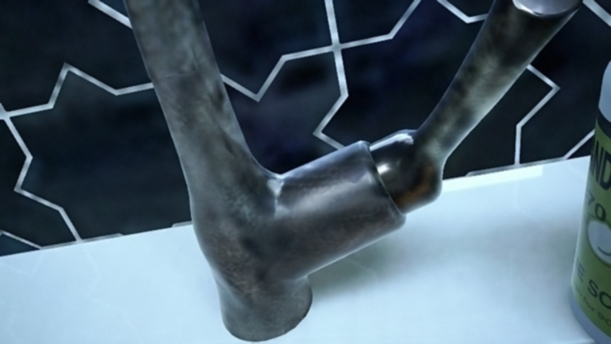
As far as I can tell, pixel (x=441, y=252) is 24.1 cm from the camera.
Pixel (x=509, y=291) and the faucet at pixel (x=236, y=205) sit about 13.9 cm from each other.
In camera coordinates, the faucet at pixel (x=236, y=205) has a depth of 18.1 cm.
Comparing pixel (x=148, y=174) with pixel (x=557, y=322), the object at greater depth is pixel (x=148, y=174).
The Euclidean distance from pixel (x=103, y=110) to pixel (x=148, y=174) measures 5.1 cm.
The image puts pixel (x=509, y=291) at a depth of 20.9 cm.
